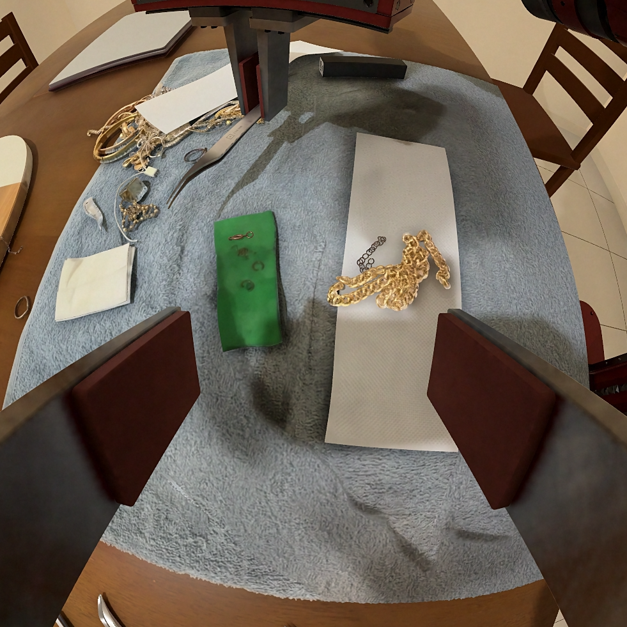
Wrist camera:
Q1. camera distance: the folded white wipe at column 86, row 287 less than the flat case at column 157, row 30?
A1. yes

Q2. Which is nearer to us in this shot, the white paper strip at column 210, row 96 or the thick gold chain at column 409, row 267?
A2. thick gold chain

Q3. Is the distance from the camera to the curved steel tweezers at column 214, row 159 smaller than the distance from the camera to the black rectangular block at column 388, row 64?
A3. yes

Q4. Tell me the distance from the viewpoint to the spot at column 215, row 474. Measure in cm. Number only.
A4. 14.1

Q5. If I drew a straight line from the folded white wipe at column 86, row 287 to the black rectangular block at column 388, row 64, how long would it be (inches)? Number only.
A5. 13.3

